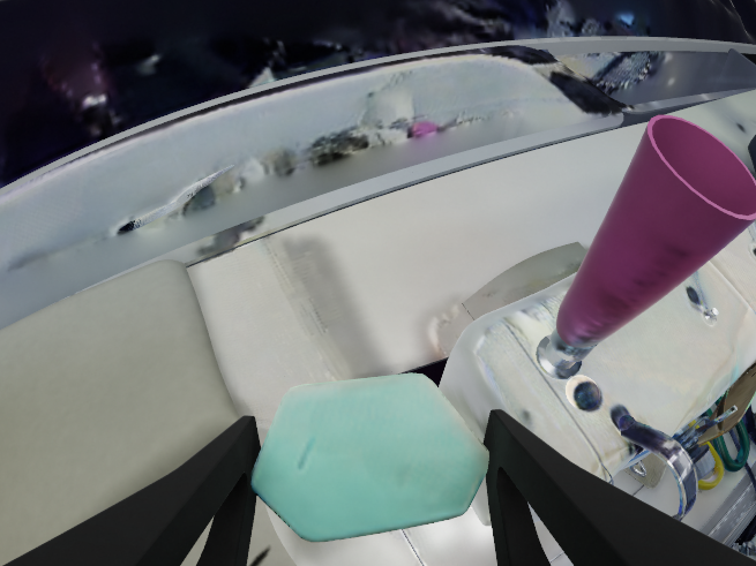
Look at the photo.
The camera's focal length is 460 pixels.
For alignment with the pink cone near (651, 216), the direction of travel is right.
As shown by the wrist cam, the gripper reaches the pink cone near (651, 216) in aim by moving up.
